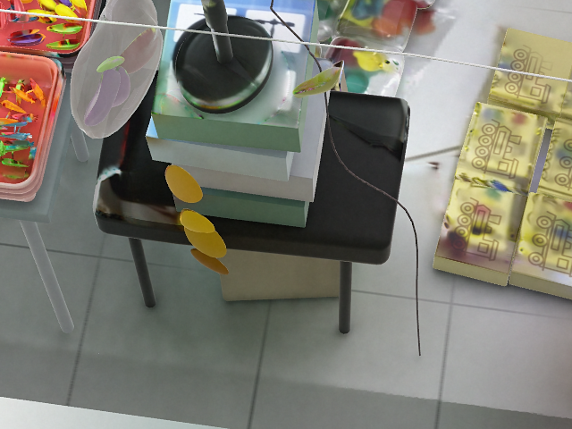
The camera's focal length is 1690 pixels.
The yellow square packet at x=502, y=131 and the spot at x=384, y=124: which is further from the camera? yellow square packet at x=502, y=131
Seen from the camera, which is farther off, the spot at x=138, y=150 or the spot at x=348, y=29? spot at x=348, y=29
depth from camera for the spot at x=105, y=143
In centimeters, please. Number only. 250
